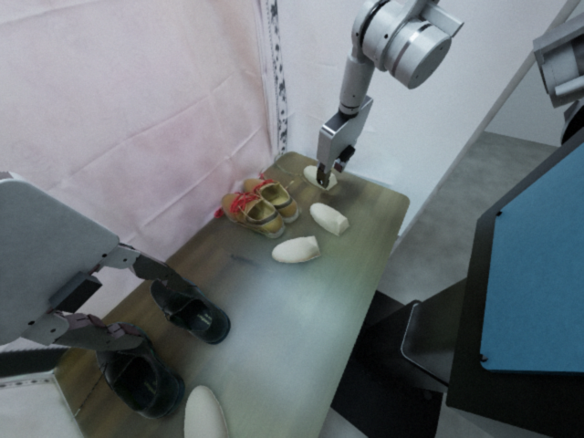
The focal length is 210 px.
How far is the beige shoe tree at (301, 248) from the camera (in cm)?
64.8
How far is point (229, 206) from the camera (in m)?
0.71
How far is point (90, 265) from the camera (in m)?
0.27
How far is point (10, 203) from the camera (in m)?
0.20
